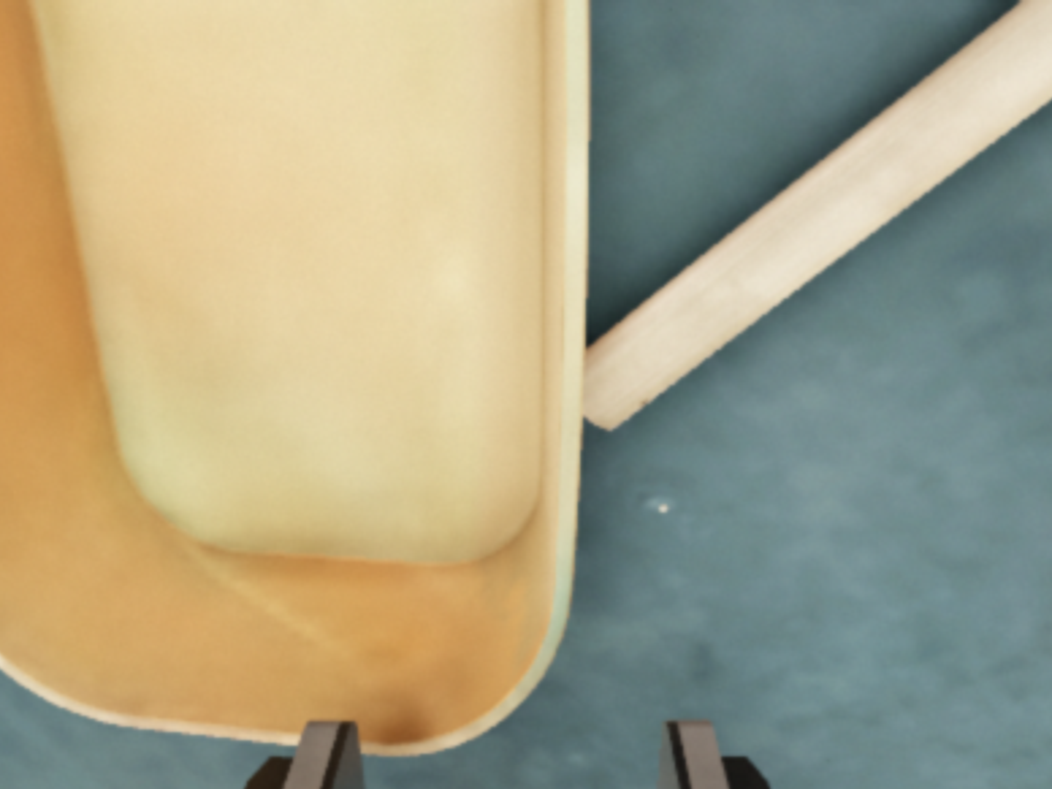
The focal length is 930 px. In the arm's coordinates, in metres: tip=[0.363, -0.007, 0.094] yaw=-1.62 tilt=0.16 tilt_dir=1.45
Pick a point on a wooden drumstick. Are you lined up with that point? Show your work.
Wooden drumstick: at (1015, 77)
Spot straight below the gripper: (571, 532)
Gap right in the picture ~ 0.068 m
Gap up in the picture ~ 0.094 m
Picture right, in the arm's axes = (cos(yaw), sin(yaw)) = (cos(-1.62), sin(-1.62)) = (-0.049, -0.999)
Picture up, in the arm's axes = (-sin(yaw), cos(yaw)) = (0.999, -0.049)
Move = gap right * picture right + gap up * picture up = 0.068 * (-0.049, -0.999) + 0.094 * (0.999, -0.049) = (0.091, -0.073) m
Target = tip + move = (0.363, -0.007) + (0.091, -0.073) = (0.454, -0.080) m
Distance to move = sqrt(0.091**2 + (-0.073)**2) = 0.117 m
Lined up (within 0.02 m)? 0.117 >= 0.02, so no
